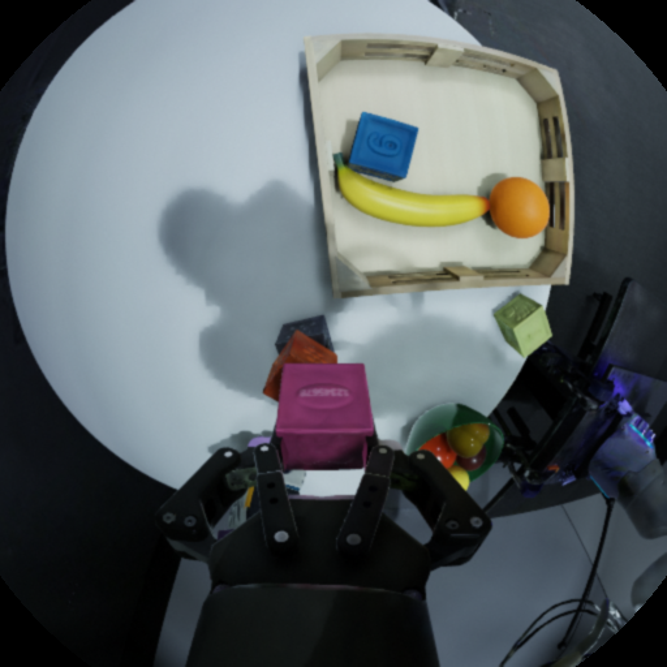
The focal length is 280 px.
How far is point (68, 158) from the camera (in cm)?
23.3
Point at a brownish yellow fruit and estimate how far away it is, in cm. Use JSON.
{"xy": [461, 438], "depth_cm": 32.2}
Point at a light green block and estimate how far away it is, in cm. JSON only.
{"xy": [517, 331], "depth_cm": 29.8}
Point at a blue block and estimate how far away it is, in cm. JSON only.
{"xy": [384, 141], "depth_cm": 21.3}
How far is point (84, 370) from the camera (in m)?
0.387
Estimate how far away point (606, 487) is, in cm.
32.1
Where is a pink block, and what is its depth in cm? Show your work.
Position in the image: (326, 440)
Opposite edges: (276, 416), (372, 416)
Apparent size = 372 − 276 = 96 px
Real size ≈ 5.3 cm
Depth = focal length × real size / apparent size = 280 × 5.3 / 96 = 15.5 cm
